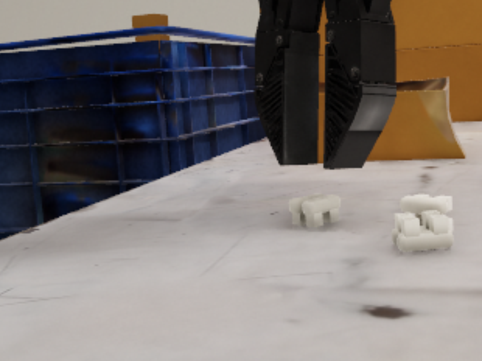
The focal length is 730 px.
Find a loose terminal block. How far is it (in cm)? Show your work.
Location: (406, 234)
Endpoints: (391, 233), (447, 228)
Size in pixels = sqrt((447 - 391)**2 + (233 - 228)**2) = 56 px
Real size ~ 2.5 cm
Distance = focal length * real size / size in pixels = 730 * 2.5 / 56 = 32.6 cm
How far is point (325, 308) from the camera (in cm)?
25.0
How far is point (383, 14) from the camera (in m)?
0.363
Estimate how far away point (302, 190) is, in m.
0.502
